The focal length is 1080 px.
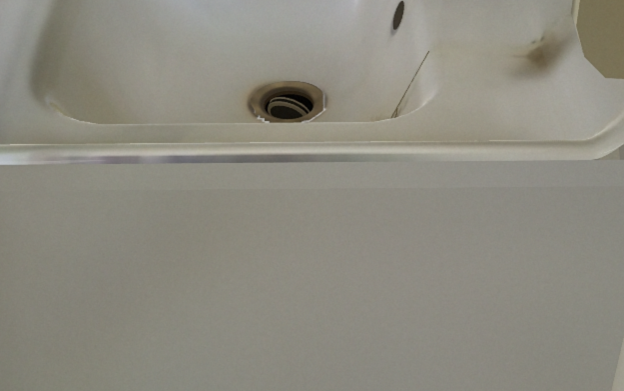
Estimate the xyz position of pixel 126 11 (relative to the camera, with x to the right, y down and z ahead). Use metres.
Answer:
(-0.162, -0.160, 0.945)

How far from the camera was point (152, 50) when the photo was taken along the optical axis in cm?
96.3

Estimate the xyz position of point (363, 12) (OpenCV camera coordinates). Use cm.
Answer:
(4.8, -17.1, 101.3)

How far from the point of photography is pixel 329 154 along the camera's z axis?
0.623 meters

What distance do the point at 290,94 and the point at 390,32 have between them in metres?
0.114

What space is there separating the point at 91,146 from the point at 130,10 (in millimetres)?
349

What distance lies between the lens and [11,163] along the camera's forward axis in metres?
0.625

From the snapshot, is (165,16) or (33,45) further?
(165,16)

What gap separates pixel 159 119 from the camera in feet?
2.950

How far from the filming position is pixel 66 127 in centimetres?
71.0

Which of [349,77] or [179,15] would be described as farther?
[179,15]

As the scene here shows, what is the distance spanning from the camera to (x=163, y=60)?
3.177 ft

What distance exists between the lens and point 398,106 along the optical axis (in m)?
0.817

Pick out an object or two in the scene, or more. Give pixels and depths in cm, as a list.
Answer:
- brass sink drain (313,92): 96.4 cm

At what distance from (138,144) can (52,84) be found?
6.36 inches

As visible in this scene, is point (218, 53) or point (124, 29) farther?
point (218, 53)

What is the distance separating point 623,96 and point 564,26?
0.125m

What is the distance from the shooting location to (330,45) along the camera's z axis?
1.013 metres
